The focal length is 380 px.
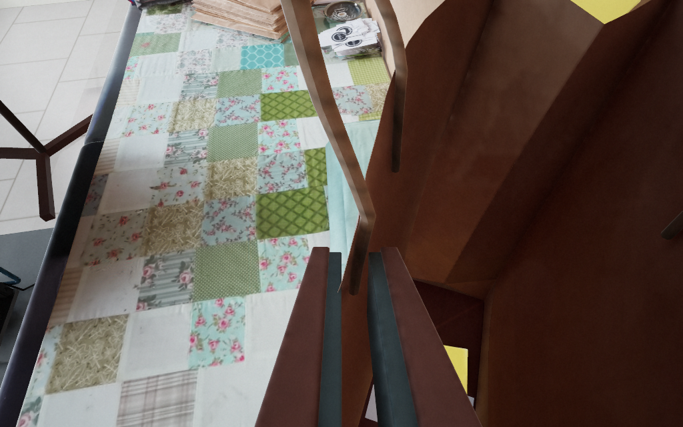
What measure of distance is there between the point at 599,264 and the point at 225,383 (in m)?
0.41

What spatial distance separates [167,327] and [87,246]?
19.3 cm

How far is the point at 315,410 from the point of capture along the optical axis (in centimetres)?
4.9

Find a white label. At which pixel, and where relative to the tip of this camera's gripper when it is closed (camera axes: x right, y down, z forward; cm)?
(368, 39), offset (5.3, -38.5, 69.1)

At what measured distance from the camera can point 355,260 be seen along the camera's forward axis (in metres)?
0.10

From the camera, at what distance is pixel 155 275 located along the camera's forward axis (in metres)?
0.52

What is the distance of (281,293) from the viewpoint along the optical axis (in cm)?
50.2

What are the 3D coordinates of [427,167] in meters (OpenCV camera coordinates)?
(0.052, -0.028, 0.228)

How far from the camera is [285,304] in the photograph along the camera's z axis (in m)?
0.49

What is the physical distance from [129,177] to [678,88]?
682mm

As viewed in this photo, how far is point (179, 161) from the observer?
64.2cm

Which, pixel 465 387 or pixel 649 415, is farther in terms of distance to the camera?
pixel 465 387

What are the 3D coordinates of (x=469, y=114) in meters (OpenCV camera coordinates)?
(0.074, -0.057, 0.217)

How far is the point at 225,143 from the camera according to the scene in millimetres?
664

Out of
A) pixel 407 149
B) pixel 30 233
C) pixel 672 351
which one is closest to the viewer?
pixel 672 351

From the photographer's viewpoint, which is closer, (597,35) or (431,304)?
(597,35)

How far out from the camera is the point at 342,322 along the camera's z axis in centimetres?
13.4
